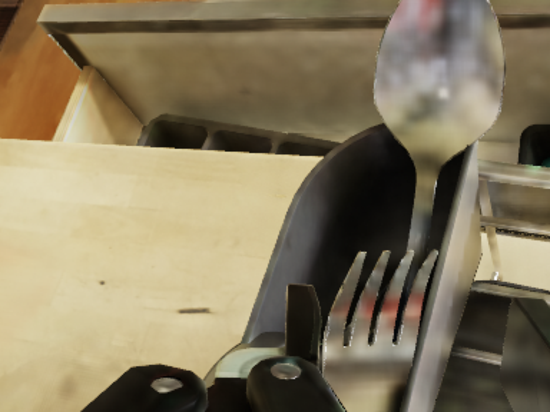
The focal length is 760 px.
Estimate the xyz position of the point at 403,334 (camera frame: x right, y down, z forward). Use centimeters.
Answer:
(3.6, 3.6, 21.0)

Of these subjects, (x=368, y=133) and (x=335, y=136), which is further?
(x=335, y=136)

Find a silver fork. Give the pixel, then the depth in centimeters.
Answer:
(367, 371), 21.3 centimeters

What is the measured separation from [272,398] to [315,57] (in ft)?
1.664

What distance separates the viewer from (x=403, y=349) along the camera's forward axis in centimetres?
21.2

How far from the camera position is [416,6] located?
0.228 meters

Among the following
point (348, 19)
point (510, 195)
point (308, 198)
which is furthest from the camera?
point (348, 19)

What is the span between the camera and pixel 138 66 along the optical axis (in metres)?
0.677

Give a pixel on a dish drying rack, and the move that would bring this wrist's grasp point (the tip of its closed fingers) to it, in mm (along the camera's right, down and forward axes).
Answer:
(526, 206), offset (70, -26, 132)

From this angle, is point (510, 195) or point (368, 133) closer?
point (368, 133)

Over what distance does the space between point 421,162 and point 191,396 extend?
0.154 m

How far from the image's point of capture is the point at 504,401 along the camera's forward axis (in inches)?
12.69

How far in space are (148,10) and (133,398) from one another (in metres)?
0.543

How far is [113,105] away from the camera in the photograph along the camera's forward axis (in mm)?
728

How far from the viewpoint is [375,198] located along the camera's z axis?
0.278m

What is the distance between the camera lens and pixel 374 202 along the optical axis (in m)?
0.279

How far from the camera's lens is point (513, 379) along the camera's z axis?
6.24 inches

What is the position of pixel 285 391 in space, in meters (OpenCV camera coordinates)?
(0.002, 0.028, 0.115)

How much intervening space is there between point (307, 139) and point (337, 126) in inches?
1.98
